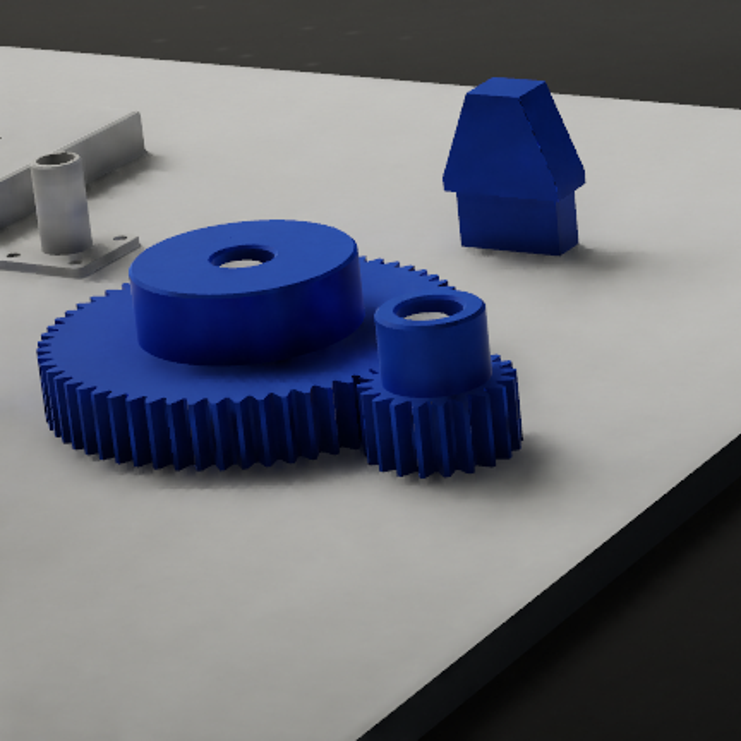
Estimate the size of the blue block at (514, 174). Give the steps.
Actual size ≈ 2.8 cm
Endpoints: (507, 250), (524, 79)
Size in the image = √((524 - 507)² + (250 - 79)²) = 172 px
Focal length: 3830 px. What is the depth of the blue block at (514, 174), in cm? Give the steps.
Depth = focal length × actual size / size in the image = 3830 × 2.8 / 172 = 62.3 cm
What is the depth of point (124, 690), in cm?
46.7
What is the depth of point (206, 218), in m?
0.637
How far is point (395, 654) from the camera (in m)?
0.471
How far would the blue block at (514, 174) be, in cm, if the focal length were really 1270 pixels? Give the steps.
Depth = focal length × actual size / size in the image = 1270 × 2.8 / 172 = 20.7 cm
